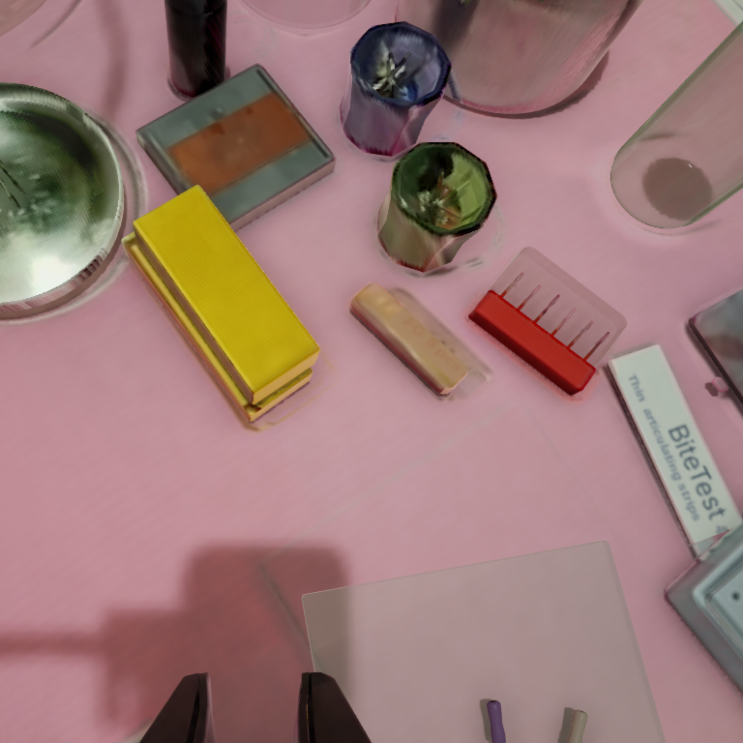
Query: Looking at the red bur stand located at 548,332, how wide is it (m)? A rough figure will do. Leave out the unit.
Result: 0.04
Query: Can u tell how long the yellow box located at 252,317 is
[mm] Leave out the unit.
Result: 65
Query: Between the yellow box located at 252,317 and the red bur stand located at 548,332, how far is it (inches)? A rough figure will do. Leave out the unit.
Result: 4
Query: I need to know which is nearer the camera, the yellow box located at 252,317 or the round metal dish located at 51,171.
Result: yellow box
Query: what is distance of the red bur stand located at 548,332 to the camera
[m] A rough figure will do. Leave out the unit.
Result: 0.21
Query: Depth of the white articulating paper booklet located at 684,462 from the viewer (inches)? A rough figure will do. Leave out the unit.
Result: 8
